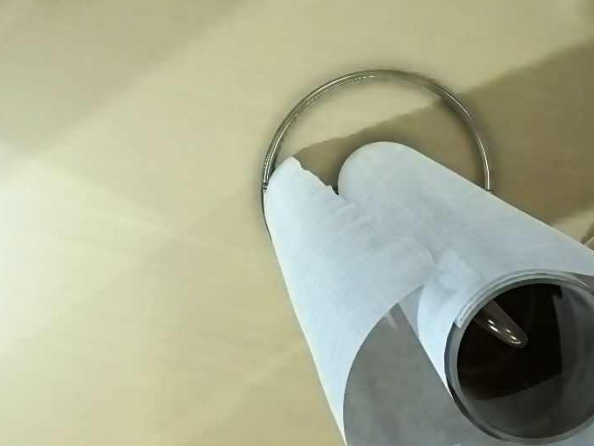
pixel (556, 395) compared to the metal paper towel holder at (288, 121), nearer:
Pixel (556, 395).
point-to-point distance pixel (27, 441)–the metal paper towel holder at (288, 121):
234 millimeters.
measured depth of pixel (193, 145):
521 millimeters.
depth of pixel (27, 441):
547 millimeters.
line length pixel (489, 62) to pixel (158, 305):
224 millimeters.
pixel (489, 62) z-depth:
521 millimeters.
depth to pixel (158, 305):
536 millimeters.
